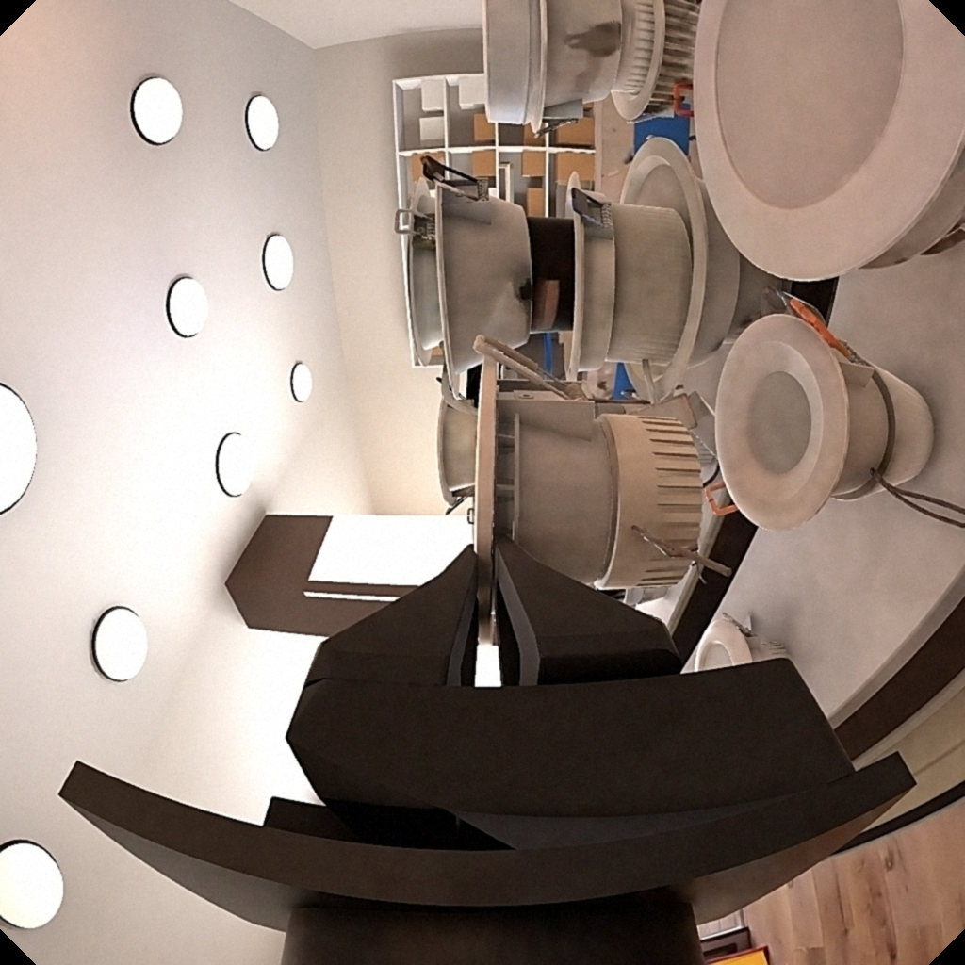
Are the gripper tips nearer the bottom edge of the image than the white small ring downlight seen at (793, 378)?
Yes.
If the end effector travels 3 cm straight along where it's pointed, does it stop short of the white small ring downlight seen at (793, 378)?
Yes.
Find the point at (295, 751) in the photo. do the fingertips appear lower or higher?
In the photo, the fingertips appear higher than the point at (295, 751).
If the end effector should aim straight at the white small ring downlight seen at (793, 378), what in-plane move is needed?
I'd say 12.5 cm to the right and 5.0 cm up.
